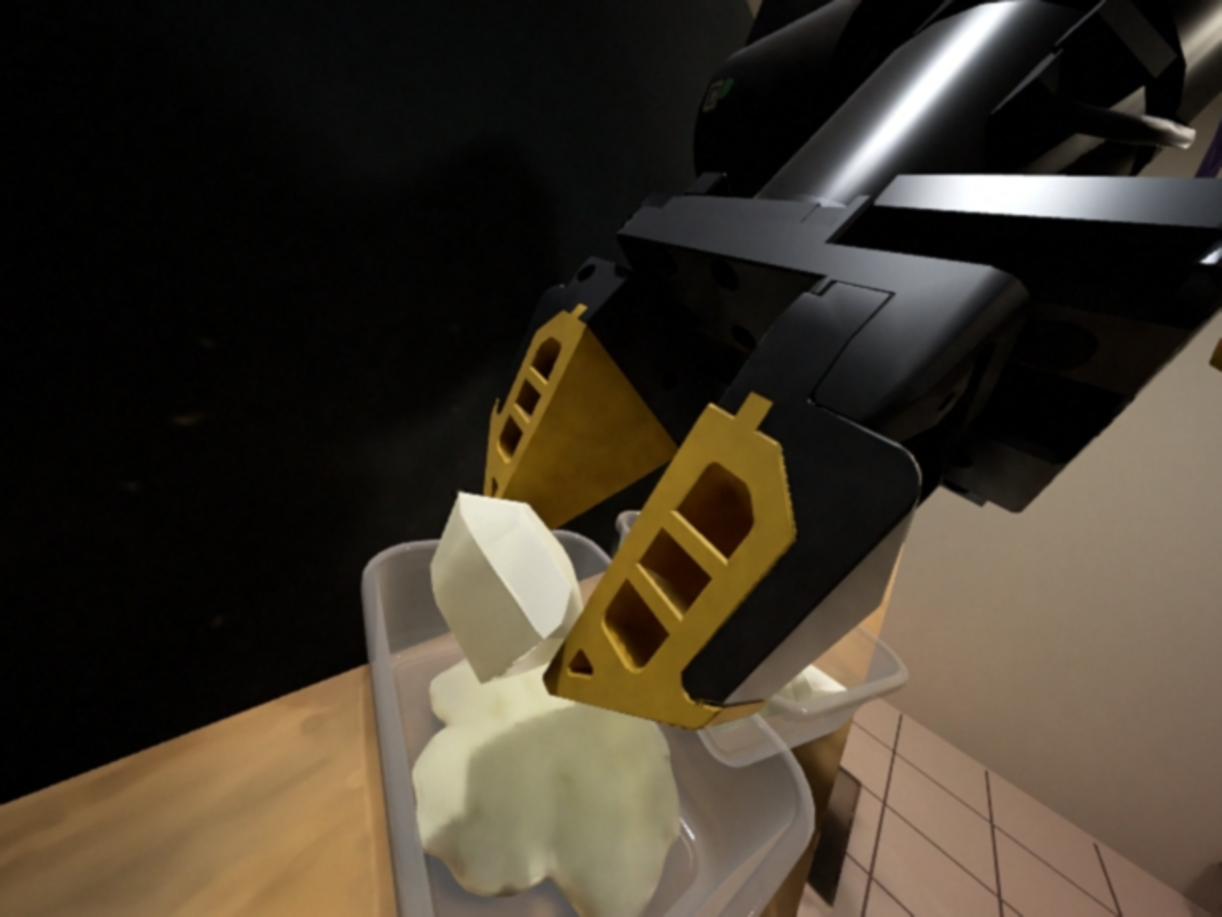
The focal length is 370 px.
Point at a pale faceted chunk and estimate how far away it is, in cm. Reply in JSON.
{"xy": [505, 548], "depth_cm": 7.2}
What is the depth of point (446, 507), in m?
0.20
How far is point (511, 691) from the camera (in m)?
0.17
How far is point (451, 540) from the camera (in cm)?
8.0
